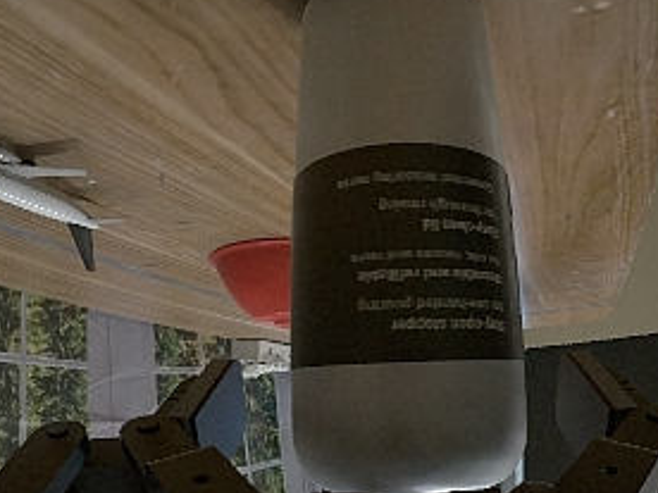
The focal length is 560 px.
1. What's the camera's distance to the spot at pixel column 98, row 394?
79.4 cm
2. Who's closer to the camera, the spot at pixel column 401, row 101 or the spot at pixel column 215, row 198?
The spot at pixel column 401, row 101
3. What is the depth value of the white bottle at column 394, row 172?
12.8 cm
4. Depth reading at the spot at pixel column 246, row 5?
17.3 cm
